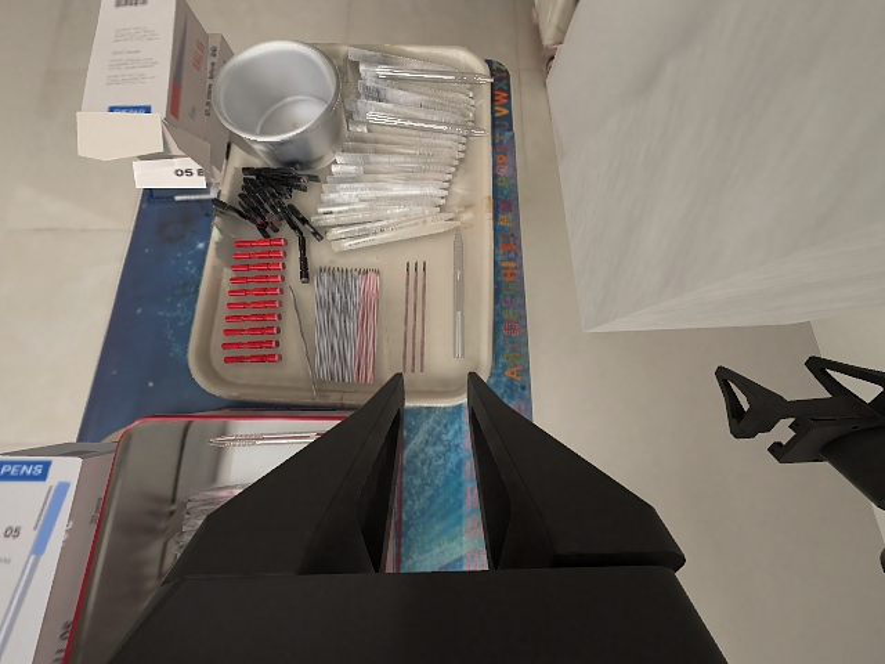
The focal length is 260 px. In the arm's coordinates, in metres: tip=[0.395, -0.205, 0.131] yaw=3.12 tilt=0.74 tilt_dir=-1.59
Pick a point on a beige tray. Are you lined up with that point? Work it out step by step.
Beige tray: pixel (249, 383)
Where the gripper would land if lowered straight down: (438, 384)
Offset right in the picture ≈ -0.161 m
Offset up in the picture ≈ 0.004 m
Picture right, in the arm's axes = (cos(yaw), sin(yaw)) = (cos(3.12), sin(3.12)) = (-1.000, 0.022)
Picture up, in the arm's axes = (-sin(yaw), cos(yaw)) = (-0.022, -1.000)
Move = offset right * picture right + offset up * picture up = -0.161 * (-1.000, 0.022) + 0.004 * (-0.022, -1.000) = (0.161, -0.008) m
Target = tip + move = (0.395, -0.205) + (0.161, -0.008) = (0.556, -0.213) m
Distance to move = sqrt(0.161^2 + (-0.008)^2) = 0.161 m
Lined up (within 0.02 m)? 0.161 >= 0.02, so no
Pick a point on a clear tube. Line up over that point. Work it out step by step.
Clear tube: pixel (457, 262)
Where the gripper would land if lowered straight down: (438, 384)
Offset right in the picture ≈ 0.020 m
Offset up in the picture ≈ 0.112 m
Picture right, in the arm's axes = (cos(yaw), sin(yaw)) = (cos(3.12), sin(3.12)) = (-1.000, 0.022)
Picture up, in the arm's axes = (-sin(yaw), cos(yaw)) = (-0.022, -1.000)
Move = offset right * picture right + offset up * picture up = 0.020 * (-1.000, 0.022) + 0.112 * (-0.022, -1.000) = (-0.022, -0.112) m
Target = tip + move = (0.395, -0.205) + (-0.022, -0.112) = (0.373, -0.317) m
Distance to move = sqrt((-0.022)^2 + (-0.112)^2) = 0.114 m
Already lined up (within 0.02 m)? 0.114 >= 0.02, so no
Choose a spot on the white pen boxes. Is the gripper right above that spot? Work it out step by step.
White pen boxes: pixel (150, 85)
Where the gripper would land if lowered straight down: (438, 384)
Offset right in the picture ≈ -0.230 m
Offset up in the picture ≈ 0.243 m
Picture right, in the arm's axes = (cos(yaw), sin(yaw)) = (cos(3.12), sin(3.12)) = (-1.000, 0.022)
Picture up, in the arm's axes = (-sin(yaw), cos(yaw)) = (-0.022, -1.000)
Move = offset right * picture right + offset up * picture up = -0.230 * (-1.000, 0.022) + 0.243 * (-0.022, -1.000) = (0.225, -0.248) m
Target = tip + move = (0.395, -0.205) + (0.225, -0.248) = (0.620, -0.453) m
Distance to move = sqrt(0.225^2 + (-0.248)^2) = 0.335 m
Lined up (within 0.02 m)? 0.335 >= 0.02, so no
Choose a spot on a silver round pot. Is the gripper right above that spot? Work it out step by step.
Silver round pot: pixel (307, 119)
Where the gripper would land if lowered straight down: (438, 384)
Offset right in the picture ≈ -0.137 m
Offset up in the picture ≈ 0.287 m
Picture right, in the arm's axes = (cos(yaw), sin(yaw)) = (cos(3.12), sin(3.12)) = (-1.000, 0.022)
Picture up, in the arm's axes = (-sin(yaw), cos(yaw)) = (-0.022, -1.000)
Move = offset right * picture right + offset up * picture up = -0.137 * (-1.000, 0.022) + 0.287 * (-0.022, -1.000) = (0.131, -0.290) m
Target = tip + move = (0.395, -0.205) + (0.131, -0.290) = (0.526, -0.495) m
Distance to move = sqrt(0.131^2 + (-0.290)^2) = 0.318 m
Lined up (within 0.02 m)? 0.318 >= 0.02, so no
